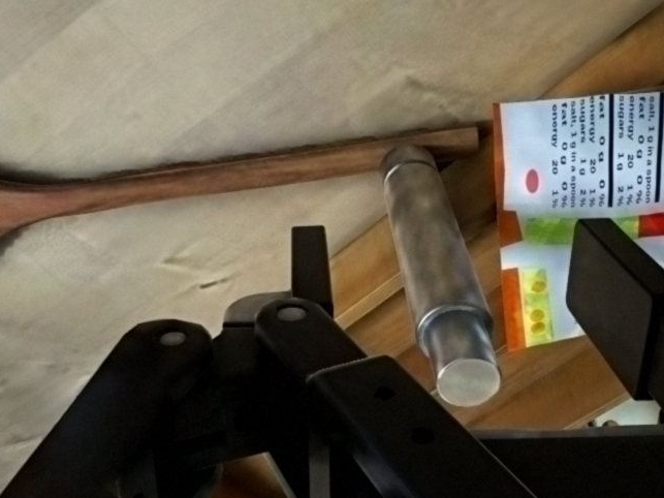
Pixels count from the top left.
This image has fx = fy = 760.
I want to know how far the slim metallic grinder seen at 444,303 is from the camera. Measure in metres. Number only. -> 0.241
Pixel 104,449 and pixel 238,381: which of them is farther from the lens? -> pixel 238,381
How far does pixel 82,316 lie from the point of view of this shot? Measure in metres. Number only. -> 0.399
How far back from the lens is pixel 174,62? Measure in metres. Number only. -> 0.330
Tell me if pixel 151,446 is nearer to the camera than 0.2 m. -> yep
